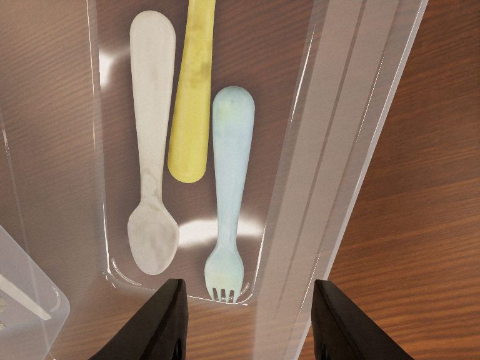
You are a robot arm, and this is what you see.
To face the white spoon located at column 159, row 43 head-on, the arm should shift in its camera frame up.
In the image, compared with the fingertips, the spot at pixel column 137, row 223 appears higher.
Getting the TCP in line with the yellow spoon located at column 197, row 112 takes 2.6 centimetres left and 1.7 centimetres up.
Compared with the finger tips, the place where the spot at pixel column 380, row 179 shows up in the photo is higher.
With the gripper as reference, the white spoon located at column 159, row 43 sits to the left.
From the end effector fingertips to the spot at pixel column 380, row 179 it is 14.1 centimetres.
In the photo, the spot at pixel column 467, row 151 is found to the right of the gripper.
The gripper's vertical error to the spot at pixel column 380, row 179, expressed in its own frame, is 2.3 centimetres down.
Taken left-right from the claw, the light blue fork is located 0.7 centimetres left.
